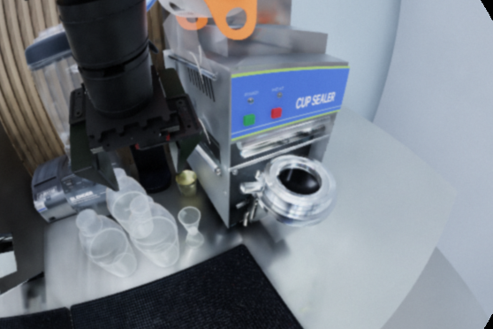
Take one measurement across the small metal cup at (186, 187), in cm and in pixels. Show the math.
Real span ≈ 7.8 cm
Edges: (186, 170), (186, 198)
Apparent span = 198 - 170 = 28 px
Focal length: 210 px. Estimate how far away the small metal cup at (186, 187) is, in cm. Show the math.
Distance from the camera = focal length × real span / apparent span = 210 × 7.8 / 28 = 58.5 cm
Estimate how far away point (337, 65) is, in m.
0.319
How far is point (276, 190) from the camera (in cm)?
39.3
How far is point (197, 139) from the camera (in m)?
0.202
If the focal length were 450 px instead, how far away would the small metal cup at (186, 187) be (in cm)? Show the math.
Distance from the camera = focal length × real span / apparent span = 450 × 7.8 / 28 = 125.4 cm
